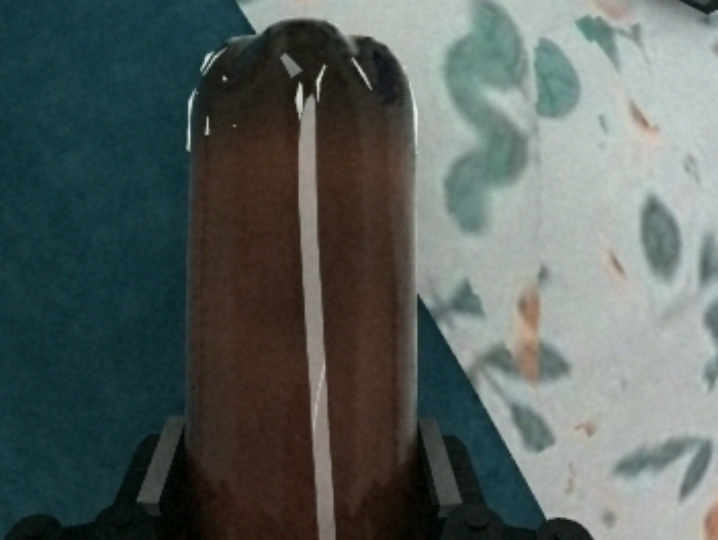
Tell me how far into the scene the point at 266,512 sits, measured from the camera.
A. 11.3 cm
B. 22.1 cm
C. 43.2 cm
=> A
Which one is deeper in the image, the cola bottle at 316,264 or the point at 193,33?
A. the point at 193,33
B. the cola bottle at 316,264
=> A
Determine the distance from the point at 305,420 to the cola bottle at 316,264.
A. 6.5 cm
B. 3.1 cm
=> B
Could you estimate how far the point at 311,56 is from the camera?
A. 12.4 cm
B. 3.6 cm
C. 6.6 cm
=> A
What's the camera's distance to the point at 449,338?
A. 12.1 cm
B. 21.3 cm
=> B
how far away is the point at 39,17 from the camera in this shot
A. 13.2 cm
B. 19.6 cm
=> B
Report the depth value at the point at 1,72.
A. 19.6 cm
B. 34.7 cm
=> A
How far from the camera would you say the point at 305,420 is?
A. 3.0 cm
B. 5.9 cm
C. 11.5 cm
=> C
